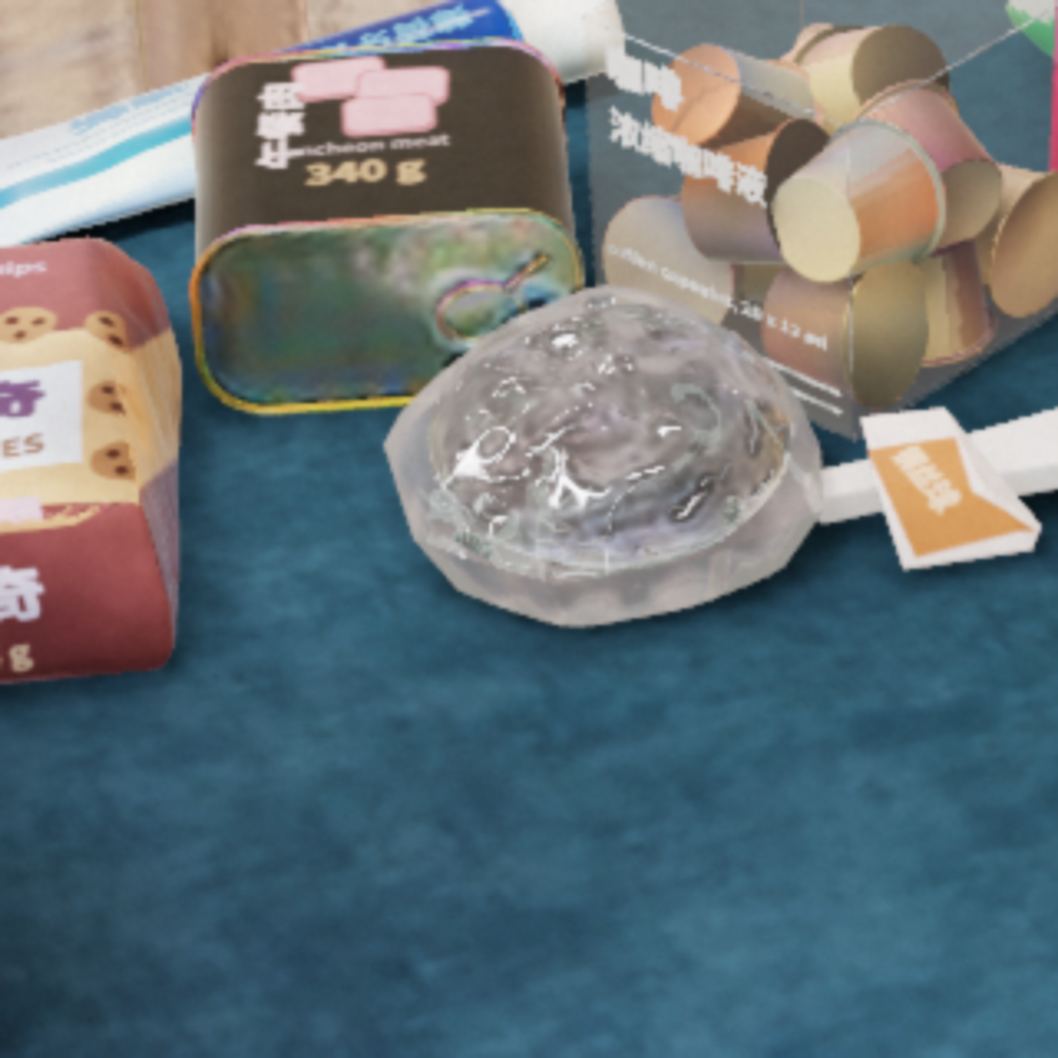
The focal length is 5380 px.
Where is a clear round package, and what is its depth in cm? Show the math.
Pixel: (610, 451)
Endpoints: (705, 317), (750, 581)
Size in pixels = sqrt((750 - 705)^2 + (581 - 317)^2) = 268 px
Real size: about 6.3 cm
Distance = focal length * real size / size in pixels = 5380 * 6.3 / 268 = 126.5 cm
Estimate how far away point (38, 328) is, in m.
1.249
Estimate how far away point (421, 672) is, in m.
1.190
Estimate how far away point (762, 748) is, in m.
1.156
